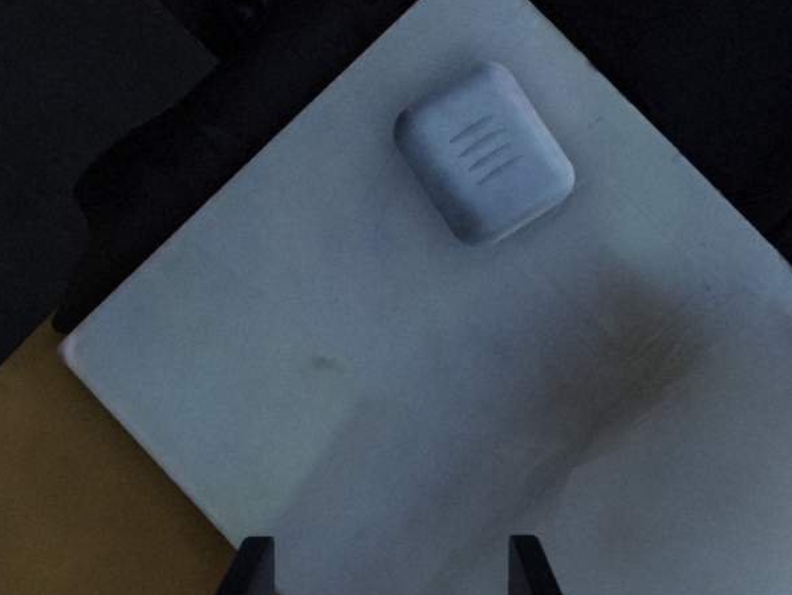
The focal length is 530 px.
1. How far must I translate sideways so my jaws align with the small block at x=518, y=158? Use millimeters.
37 mm right.
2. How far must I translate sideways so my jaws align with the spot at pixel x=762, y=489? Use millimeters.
122 mm right.
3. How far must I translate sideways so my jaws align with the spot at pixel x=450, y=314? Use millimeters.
18 mm right.
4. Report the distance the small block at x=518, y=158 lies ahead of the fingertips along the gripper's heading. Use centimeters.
Around 2.7 cm to go.
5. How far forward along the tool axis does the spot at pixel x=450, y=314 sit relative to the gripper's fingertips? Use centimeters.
4.9 cm.
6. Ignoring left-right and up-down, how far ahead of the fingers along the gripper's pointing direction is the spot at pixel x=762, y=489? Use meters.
0.047 m.
